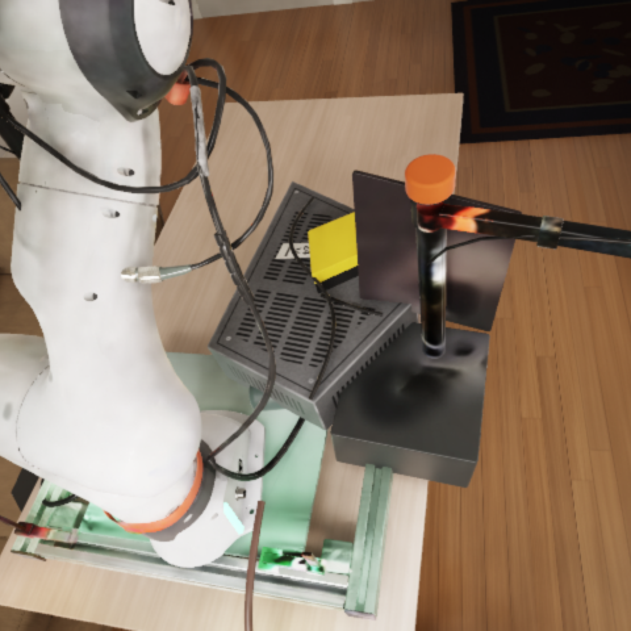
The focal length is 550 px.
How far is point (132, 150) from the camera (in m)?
0.433
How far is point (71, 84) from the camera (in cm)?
36.0
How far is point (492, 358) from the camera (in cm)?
169.5
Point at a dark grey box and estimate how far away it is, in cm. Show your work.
Position in the image: (391, 429)
Edges: (348, 385), (482, 411)
Span in pixels = √((482 - 348)² + (411 - 385)²) = 136 px
Physical span ≈ 18.3 cm
Depth = focal length × physical span / span in pixels = 550 × 18.3 / 136 = 74.0 cm
